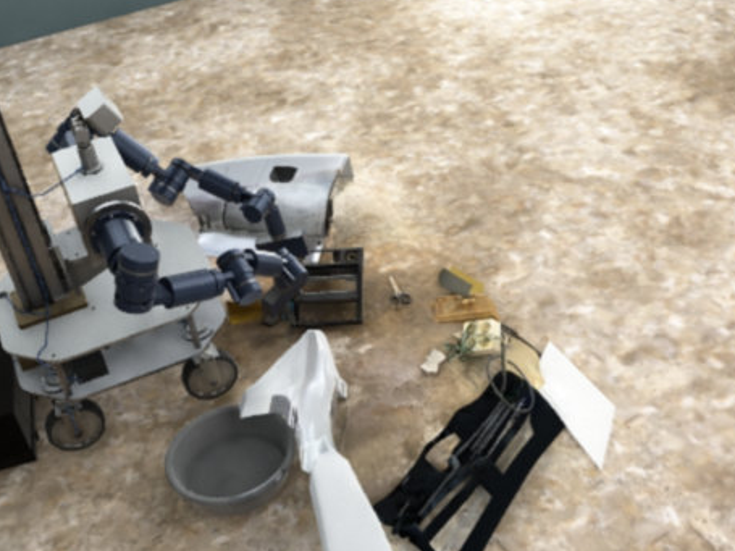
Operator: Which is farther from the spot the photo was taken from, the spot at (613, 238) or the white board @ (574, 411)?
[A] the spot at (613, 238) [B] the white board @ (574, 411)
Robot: [A]
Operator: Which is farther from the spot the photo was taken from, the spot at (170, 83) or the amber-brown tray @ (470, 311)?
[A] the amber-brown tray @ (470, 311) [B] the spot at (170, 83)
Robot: [B]
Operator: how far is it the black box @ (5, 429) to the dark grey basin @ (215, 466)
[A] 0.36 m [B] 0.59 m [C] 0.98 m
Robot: [B]
